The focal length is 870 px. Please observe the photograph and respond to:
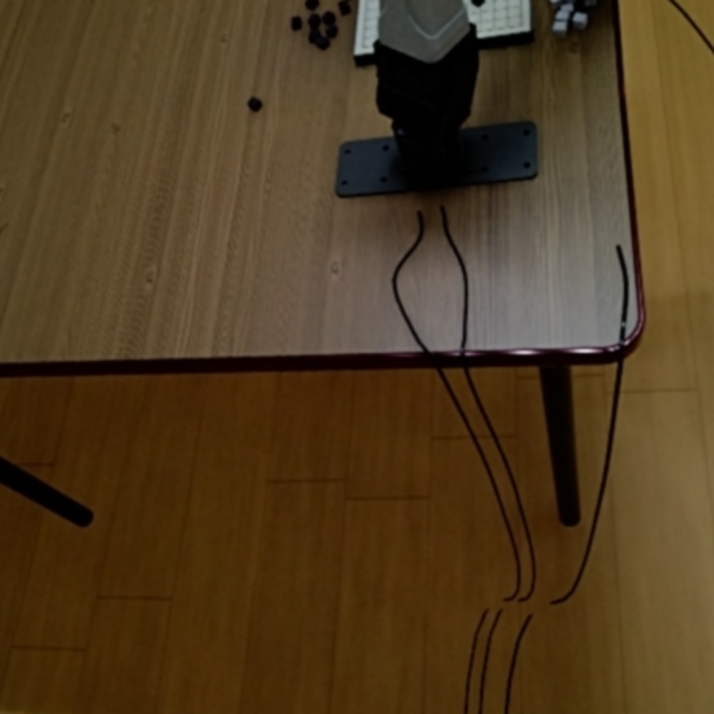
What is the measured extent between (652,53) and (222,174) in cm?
124.6

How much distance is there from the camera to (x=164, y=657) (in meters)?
1.481

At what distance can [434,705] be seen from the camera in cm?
134.4

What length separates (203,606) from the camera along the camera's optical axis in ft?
4.941

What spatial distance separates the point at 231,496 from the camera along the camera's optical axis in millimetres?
1588

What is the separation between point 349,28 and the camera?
0.981 meters

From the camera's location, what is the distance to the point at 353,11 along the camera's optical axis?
0.992m

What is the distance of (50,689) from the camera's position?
1504 millimetres

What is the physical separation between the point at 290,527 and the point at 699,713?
0.703m

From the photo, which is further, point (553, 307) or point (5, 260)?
point (5, 260)

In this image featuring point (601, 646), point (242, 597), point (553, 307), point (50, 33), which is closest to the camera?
point (553, 307)

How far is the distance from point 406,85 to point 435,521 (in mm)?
882

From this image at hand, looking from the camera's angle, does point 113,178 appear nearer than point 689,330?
Yes

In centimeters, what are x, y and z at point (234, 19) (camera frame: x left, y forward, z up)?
(14.5, 103.6, 40.1)

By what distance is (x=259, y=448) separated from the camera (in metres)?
1.619

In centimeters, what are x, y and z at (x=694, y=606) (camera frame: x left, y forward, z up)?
(-51.0, 131.9, -37.7)

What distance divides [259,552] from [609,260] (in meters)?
0.955

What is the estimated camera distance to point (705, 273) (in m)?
1.562

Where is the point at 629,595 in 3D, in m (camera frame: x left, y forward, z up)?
(-0.421, 1.348, -0.369)

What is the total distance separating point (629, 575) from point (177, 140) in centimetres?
94.0

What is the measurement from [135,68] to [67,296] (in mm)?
314

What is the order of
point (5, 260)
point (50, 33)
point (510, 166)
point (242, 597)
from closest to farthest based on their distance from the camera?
point (510, 166) → point (5, 260) → point (50, 33) → point (242, 597)

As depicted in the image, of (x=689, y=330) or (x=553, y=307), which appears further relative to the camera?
(x=689, y=330)
